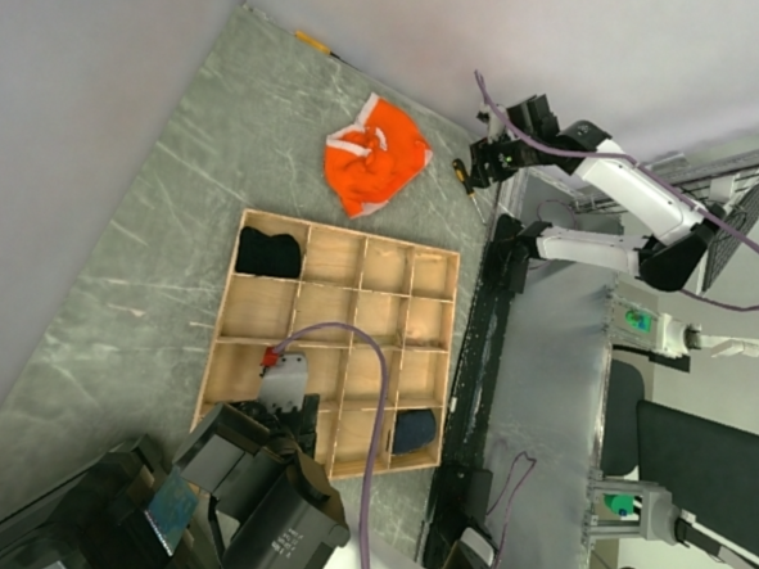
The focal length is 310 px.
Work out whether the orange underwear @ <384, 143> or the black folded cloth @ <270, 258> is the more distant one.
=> Between the orange underwear @ <384, 143> and the black folded cloth @ <270, 258>, the one lying at greater depth is the orange underwear.
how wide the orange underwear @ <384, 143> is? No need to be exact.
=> From the image, the width of the orange underwear @ <384, 143> is estimated at 7in.
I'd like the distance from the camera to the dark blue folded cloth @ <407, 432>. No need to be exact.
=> From the viewpoint of this photo, the dark blue folded cloth @ <407, 432> is 24in away.
